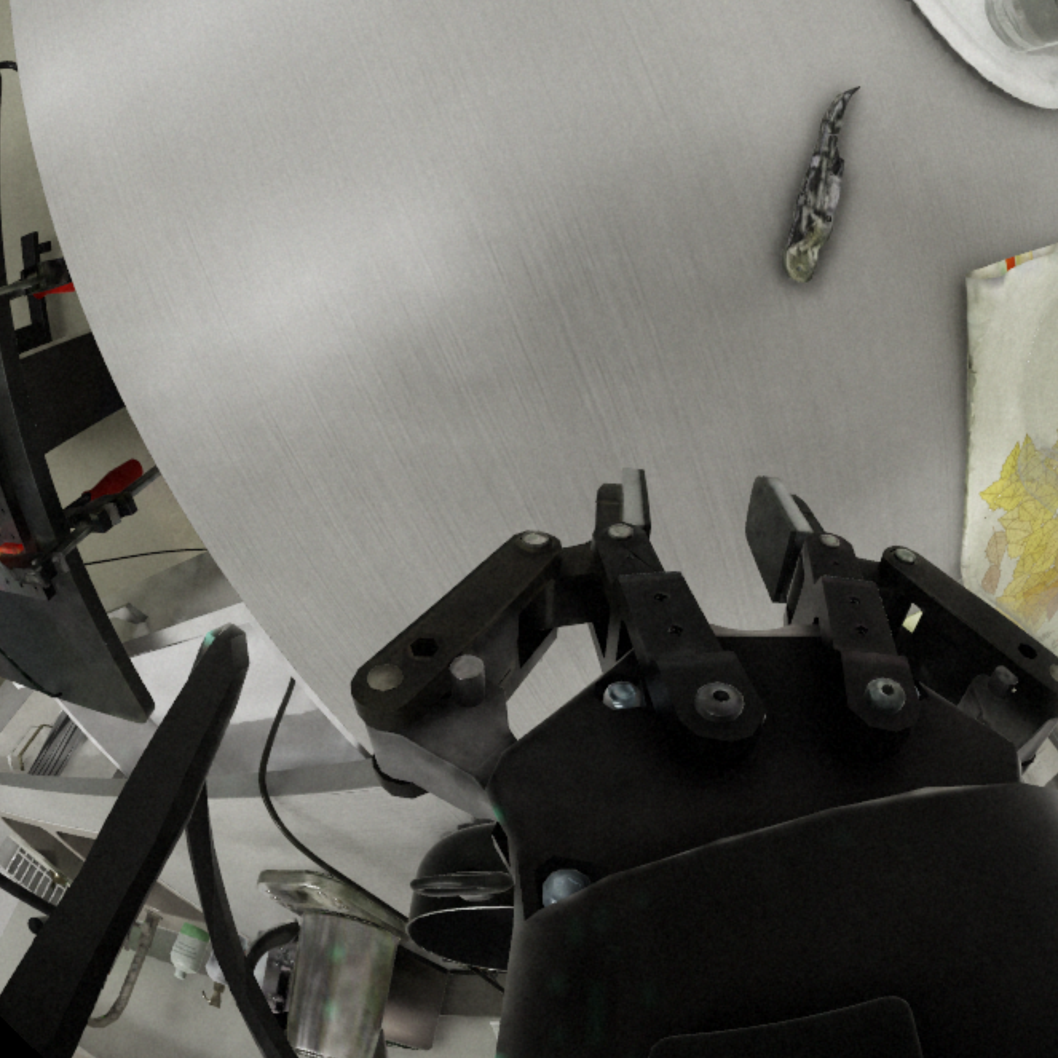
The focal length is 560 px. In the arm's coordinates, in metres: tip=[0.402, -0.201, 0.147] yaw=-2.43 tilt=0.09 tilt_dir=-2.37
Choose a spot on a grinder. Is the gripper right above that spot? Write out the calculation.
Grinder: pixel (1014, 3)
Spot straight below the gripper: (634, 380)
Error right in the picture: about 0.216 m
Error up in the picture: about 0.268 m
Picture right, in the arm's axes = (cos(yaw), sin(yaw)) = (cos(-2.43), sin(-2.43)) = (-0.757, -0.653)
Picture up, in the arm's axes = (-sin(yaw), cos(yaw)) = (0.653, -0.757)
Move = error right * picture right + error up * picture up = 0.216 * (-0.757, -0.653) + 0.268 * (0.653, -0.757) = (0.011, -0.344) m
Goal = tip + move = (0.402, -0.201) + (0.011, -0.344) = (0.413, -0.545) m
Length of the move = sqrt(0.011^2 + (-0.344)^2) = 0.344 m
Lined up (within 0.02 m)? 0.344 >= 0.02, so no
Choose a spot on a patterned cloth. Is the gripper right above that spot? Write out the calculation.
Patterned cloth: pixel (993, 436)
Spot straight below the gripper: (634, 380)
Error right in the picture: about 0.262 m
Error up in the picture: about -0.017 m
Picture right, in the arm's axes = (cos(yaw), sin(yaw)) = (cos(-2.43), sin(-2.43)) = (-0.757, -0.653)
Picture up, in the arm's axes = (-sin(yaw), cos(yaw)) = (0.653, -0.757)
Move = error right * picture right + error up * picture up = 0.262 * (-0.757, -0.653) + (-0.017) * (0.653, -0.757) = (-0.209, -0.158) m
Goal = tip + move = (0.402, -0.201) + (-0.209, -0.158) = (0.193, -0.359) m
Length of the move = sqrt((-0.209)^2 + (-0.158)^2) = 0.262 m
Lined up (within 0.02 m)? 0.262 >= 0.02, so no
